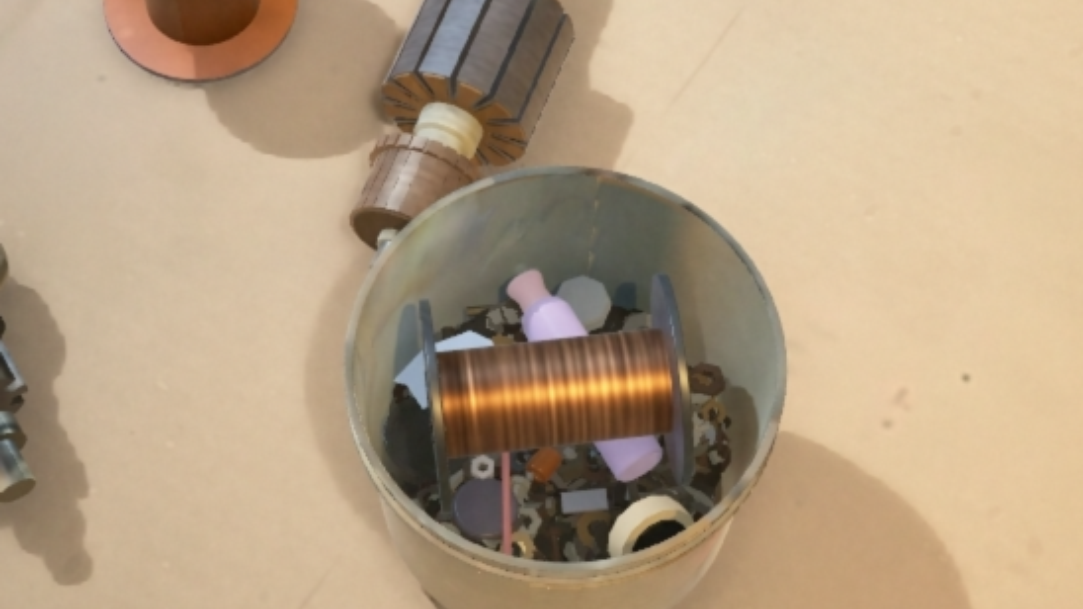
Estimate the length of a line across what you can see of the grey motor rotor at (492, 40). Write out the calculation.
Actual span ≈ 4.5 cm
Opposite edges: (419, 9), (560, 70)
Span in pixels = sqrt((560 - 419)^2 + (70 - 9)^2) = 154 px
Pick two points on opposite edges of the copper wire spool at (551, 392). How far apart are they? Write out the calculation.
Actual span ≈ 6.5 cm
Opposite edges: (426, 407), (689, 377)
Span in pixels = sqrt((689 - 426)^2 + (407 - 377)^2) = 265 px
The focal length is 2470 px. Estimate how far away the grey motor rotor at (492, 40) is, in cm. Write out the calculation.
Distance = focal length * actual span / span in pixels = 2470 * 4.5 / 154 = 72.2 cm
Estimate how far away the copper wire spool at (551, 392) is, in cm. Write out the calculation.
Distance = focal length * actual span / span in pixels = 2470 * 6.5 / 265 = 60.6 cm
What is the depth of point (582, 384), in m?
0.62
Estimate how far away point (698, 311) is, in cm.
67.3
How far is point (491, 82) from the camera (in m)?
0.70
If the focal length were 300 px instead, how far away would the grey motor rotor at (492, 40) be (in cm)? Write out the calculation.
Distance = focal length * actual span / span in pixels = 300 * 4.5 / 154 = 8.8 cm
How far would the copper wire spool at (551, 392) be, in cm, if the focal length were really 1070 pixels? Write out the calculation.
Distance = focal length * actual span / span in pixels = 1070 * 6.5 / 265 = 26.2 cm
